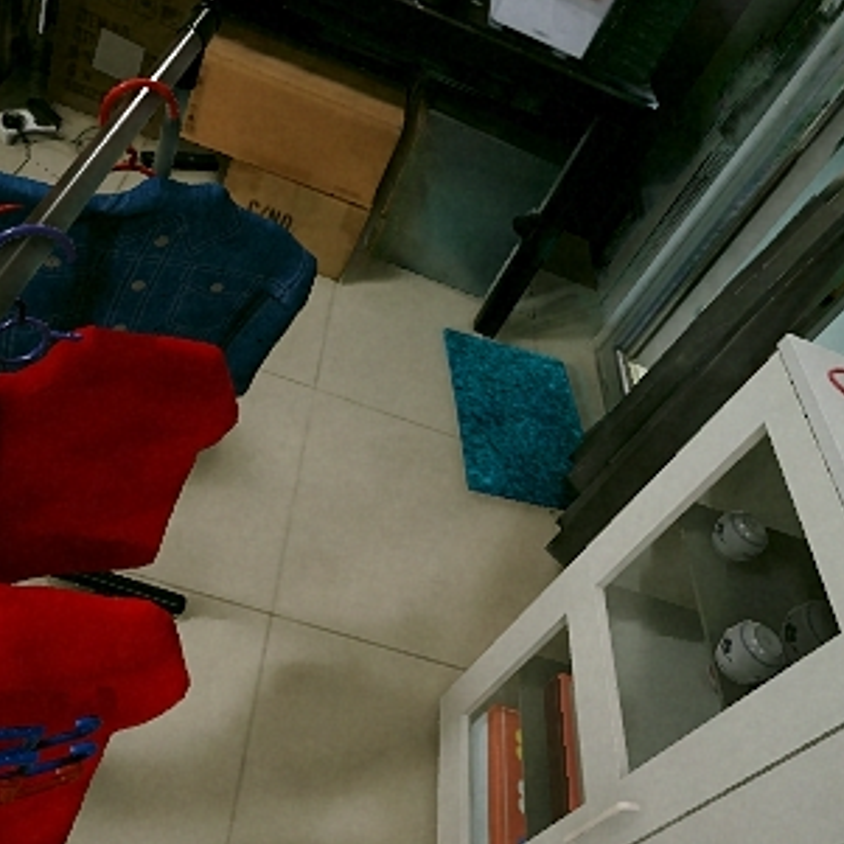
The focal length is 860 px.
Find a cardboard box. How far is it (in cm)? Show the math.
Pixel: (276, 82)
Endpoints: (272, 173), (318, 50)
Span in pixels = √((318 - 272)² + (173 - 50)²) = 131 px
Actual span ≈ 31.0 cm
Distance from the camera = focal length · actual span / span in pixels = 860 · 31.0 / 131 = 203.5 cm
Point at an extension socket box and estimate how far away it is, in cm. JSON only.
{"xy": [43, 127], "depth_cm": 216.9}
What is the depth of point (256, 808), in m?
1.284
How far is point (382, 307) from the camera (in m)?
2.256
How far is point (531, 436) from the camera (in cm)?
208.0
